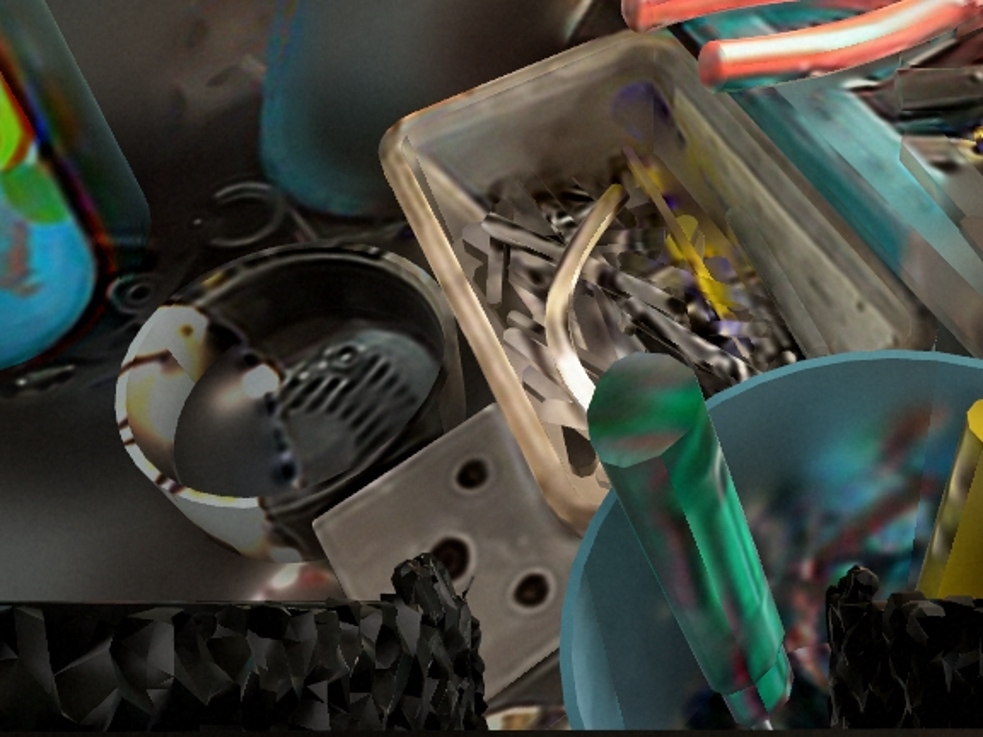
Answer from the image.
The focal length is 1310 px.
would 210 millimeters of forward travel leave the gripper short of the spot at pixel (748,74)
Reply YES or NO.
YES
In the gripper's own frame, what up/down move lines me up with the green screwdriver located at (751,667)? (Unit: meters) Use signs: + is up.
-0.057
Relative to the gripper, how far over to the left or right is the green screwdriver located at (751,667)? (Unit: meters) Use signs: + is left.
-0.019
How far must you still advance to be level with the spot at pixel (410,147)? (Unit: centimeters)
32.0
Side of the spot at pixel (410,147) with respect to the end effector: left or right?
left
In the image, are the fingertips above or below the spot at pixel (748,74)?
below
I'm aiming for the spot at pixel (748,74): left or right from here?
right
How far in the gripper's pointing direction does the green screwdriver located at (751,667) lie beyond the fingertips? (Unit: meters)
0.126
